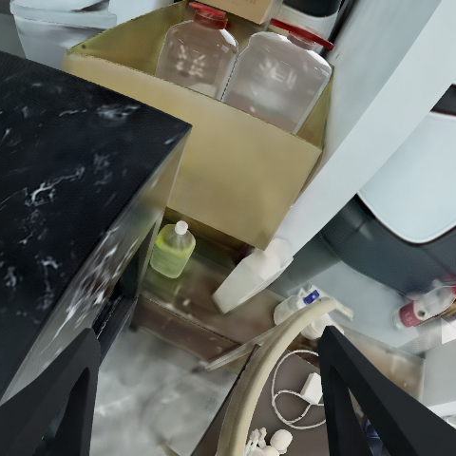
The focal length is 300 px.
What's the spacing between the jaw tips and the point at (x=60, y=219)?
I estimate 17.8 centimeters.
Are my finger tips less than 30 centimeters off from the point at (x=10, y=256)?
yep
